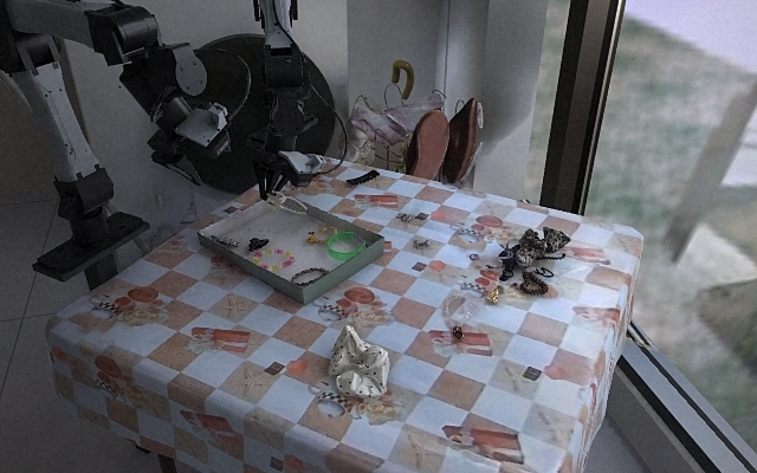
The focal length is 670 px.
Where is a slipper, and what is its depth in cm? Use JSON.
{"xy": [426, 147], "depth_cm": 178.2}
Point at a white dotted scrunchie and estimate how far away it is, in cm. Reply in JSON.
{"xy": [353, 350], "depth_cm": 99.7}
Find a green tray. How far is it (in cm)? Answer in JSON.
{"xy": [284, 229], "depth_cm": 132.9}
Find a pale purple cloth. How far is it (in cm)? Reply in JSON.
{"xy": [409, 111], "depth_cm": 194.4}
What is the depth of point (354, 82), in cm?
229.0
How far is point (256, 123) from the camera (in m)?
1.982
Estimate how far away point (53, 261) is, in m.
1.200
